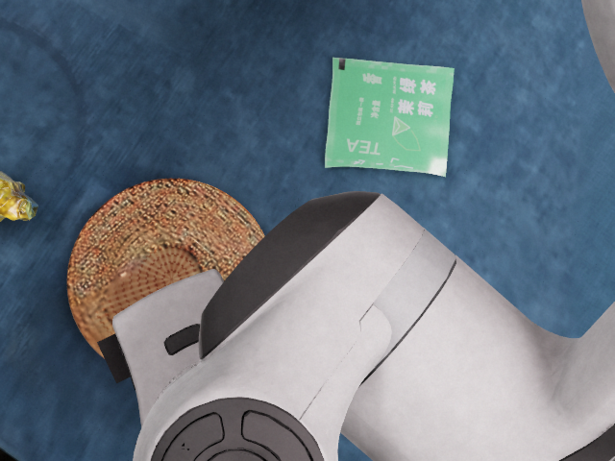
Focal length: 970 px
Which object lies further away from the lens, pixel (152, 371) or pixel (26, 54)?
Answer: pixel (26, 54)
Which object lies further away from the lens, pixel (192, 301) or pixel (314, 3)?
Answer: pixel (314, 3)
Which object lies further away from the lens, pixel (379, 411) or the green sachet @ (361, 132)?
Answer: the green sachet @ (361, 132)
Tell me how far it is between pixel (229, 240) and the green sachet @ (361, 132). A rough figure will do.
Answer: around 13 cm
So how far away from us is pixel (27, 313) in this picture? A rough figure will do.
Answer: around 73 cm
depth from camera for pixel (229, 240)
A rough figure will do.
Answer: around 74 cm
